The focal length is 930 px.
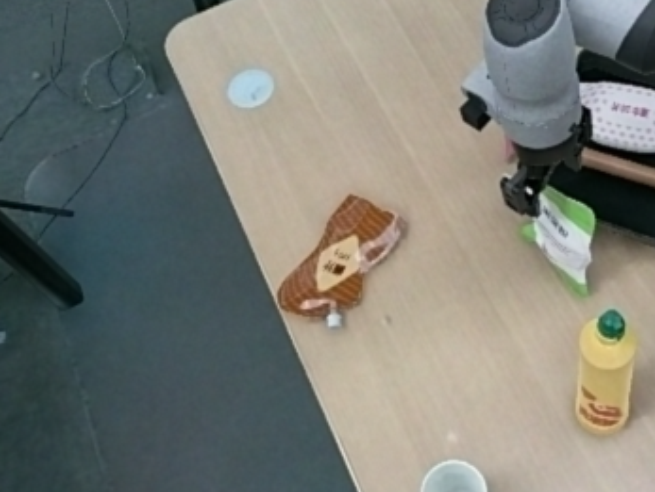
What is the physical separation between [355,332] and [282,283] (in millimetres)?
134

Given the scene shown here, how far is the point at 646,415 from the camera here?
1106 mm

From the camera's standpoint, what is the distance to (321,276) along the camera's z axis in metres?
1.300

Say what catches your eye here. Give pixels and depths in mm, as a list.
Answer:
- brown sauce pouch (323, 291): 1287 mm

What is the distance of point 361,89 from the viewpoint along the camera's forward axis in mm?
1455

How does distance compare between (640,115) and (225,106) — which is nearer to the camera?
(640,115)

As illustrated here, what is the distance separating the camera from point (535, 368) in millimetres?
1171

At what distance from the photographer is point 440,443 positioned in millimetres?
1157

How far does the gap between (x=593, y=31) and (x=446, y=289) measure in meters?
0.493

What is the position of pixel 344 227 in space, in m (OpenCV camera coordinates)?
(0.025, -0.027, 1.320)

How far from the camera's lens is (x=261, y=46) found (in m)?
1.546

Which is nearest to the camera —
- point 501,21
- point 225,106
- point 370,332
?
point 501,21

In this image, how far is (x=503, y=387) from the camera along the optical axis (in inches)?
46.08

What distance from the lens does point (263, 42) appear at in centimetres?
154.9

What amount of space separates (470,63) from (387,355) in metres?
0.497

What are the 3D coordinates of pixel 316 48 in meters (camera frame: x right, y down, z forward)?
(-0.017, -0.322, 1.518)

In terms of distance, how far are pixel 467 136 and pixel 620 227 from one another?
0.285 metres
